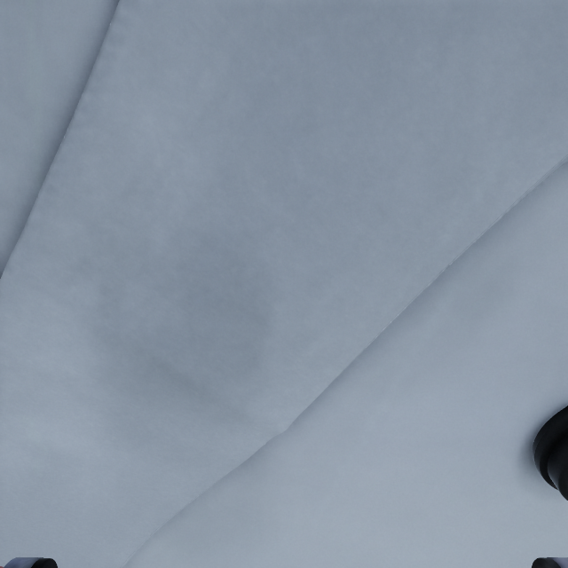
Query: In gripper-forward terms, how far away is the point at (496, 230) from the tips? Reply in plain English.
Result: Along where the gripper points, the separation between its tips and the point at (496, 230) is 82 mm.
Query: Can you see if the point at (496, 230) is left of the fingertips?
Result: No.
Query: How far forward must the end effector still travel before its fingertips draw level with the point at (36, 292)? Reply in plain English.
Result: The approach depth from the fingertips to the point at (36, 292) is about 80 mm.
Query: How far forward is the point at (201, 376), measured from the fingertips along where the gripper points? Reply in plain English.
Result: Looking down the gripper's axis, the fingertips are behind the point at (201, 376) by 88 mm.
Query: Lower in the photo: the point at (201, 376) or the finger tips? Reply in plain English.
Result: The finger tips are lower in the photo.
